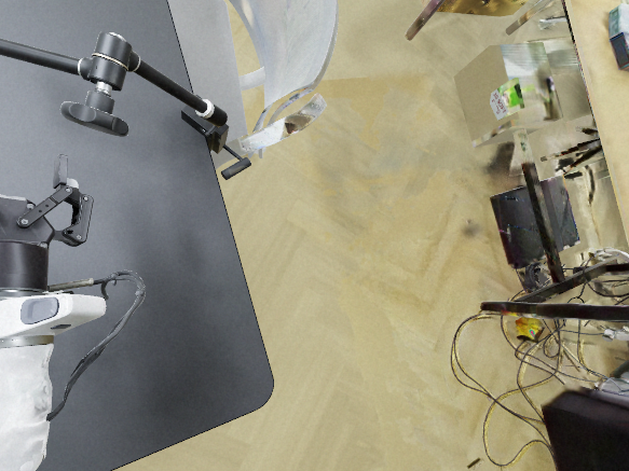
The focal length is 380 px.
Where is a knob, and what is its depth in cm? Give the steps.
Position in the image: (97, 99)
Opposite edges: (91, 128), (104, 92)
Size in the image = √((104 - 91)² + (128 - 92)²) = 38 px
Actual size ≈ 4.8 cm
Depth = focal length · actual size / size in the image = 380 · 4.8 / 38 = 48.0 cm
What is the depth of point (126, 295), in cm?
65.5
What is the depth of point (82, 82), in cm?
66.4
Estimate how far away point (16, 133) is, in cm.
62.0
